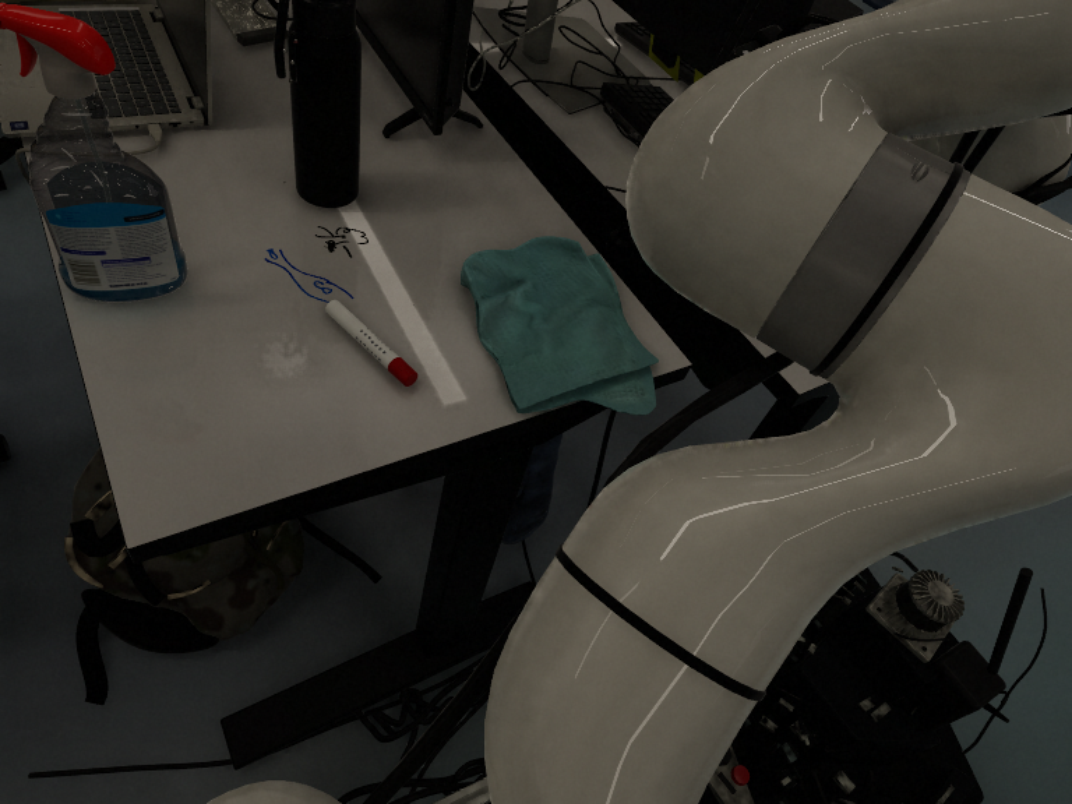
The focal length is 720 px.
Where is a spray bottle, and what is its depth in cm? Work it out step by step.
Position in the image: (124, 250)
Opposite edges: (68, 99), (137, 301)
Size in pixels = √((137 - 68)² + (301 - 99)²) = 213 px
Physical size ≈ 20.3 cm
Depth = focal length · physical size / size in pixels = 720 · 20.3 / 213 = 68.6 cm
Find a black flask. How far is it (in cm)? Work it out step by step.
Position in the image: (334, 39)
Opposite edges: (291, 105), (361, 96)
Size in pixels = √((361 - 291)² + (105 - 96)²) = 71 px
Physical size ≈ 7.8 cm
Depth = focal length · physical size / size in pixels = 720 · 7.8 / 71 = 79.1 cm
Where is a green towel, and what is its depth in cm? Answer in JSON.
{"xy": [553, 288], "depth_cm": 85.0}
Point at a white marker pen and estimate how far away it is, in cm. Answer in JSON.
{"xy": [405, 376], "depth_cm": 73.1}
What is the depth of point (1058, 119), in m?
0.51
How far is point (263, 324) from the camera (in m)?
0.76
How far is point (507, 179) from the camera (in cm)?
101.9
